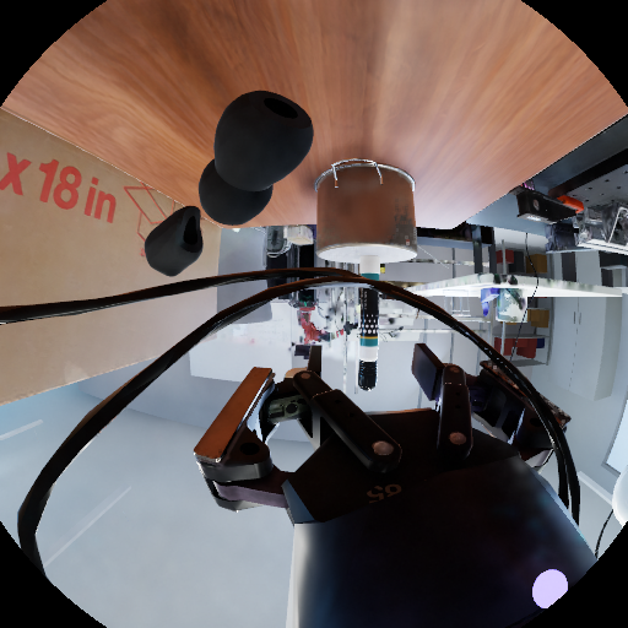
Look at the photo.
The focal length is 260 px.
left/right distance from the fingertips to the point at (x=189, y=157)
Report lengths in inches. Tell me briefly.
Answer:
Around 5.1 inches to the left.
left/right distance from the fingertips to the point at (x=147, y=266)
Report lengths in inches. Tell me briefly.
Answer:
Around 8.0 inches to the left.
What's the approach-axis offset to the silver metal pot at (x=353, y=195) from the fingertips? Report lengths in inches. Tell me briefly.
Answer:
I'd say 1.7 inches.
Euclidean distance, fingertips → the point at (x=357, y=191)? Report lengths in inches. Tell me briefly.
Answer:
It's 4.7 inches.
How far past the fingertips, in the pointing direction, is the point at (x=189, y=157)? Report lengths in inches. Tell me briefly.
Answer:
1.0 inches.
What horizontal-and-vertical displacement aligns the gripper with the silver metal pot? Report lengths in inches. Tell me briefly.
Answer:
Shift 0.3 inches to the left and 4.3 inches up.
Which one, up or down in the camera frame, makes the tool point straight at the point at (x=147, y=266)? Tell me briefly.
Answer:
Up in the wrist-cam view.
For alignment with the point at (x=189, y=157), how much vertical motion in the tool frame does the gripper need? Report lengths in inches. Tell me briefly.
Answer:
Should be 5.6 inches up.
